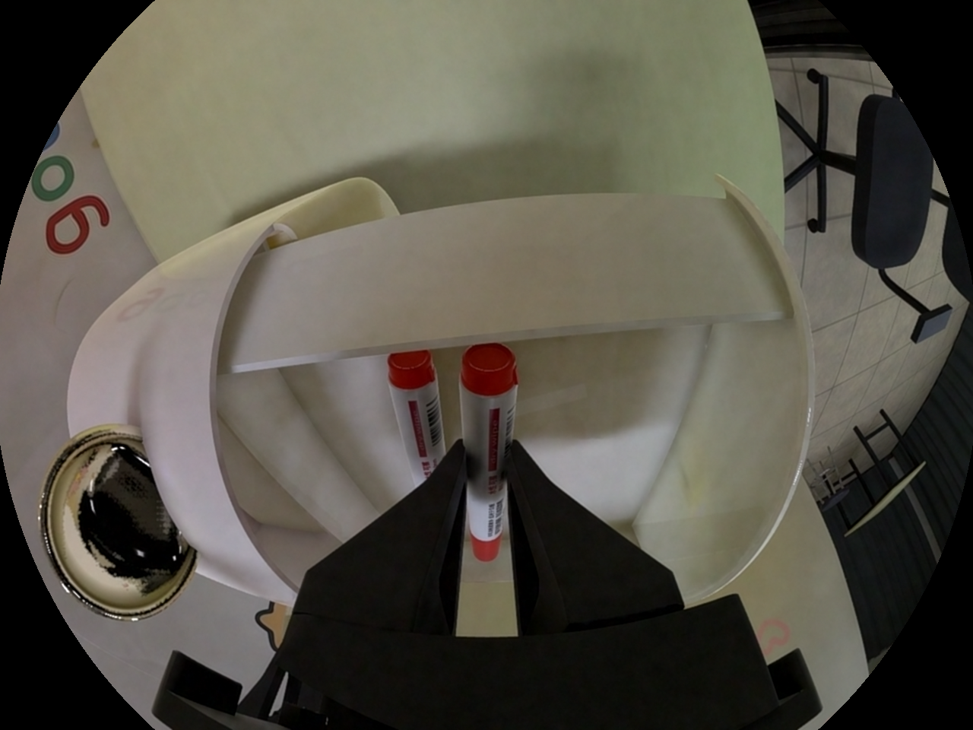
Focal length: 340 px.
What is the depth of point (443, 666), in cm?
3.1
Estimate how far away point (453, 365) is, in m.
0.112
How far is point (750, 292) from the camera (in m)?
0.060
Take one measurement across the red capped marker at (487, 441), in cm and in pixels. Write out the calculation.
True size ≈ 1.5 cm
Edge pixels: (463, 441), (512, 441)
Size in pixels = 512 − 463 = 49 px
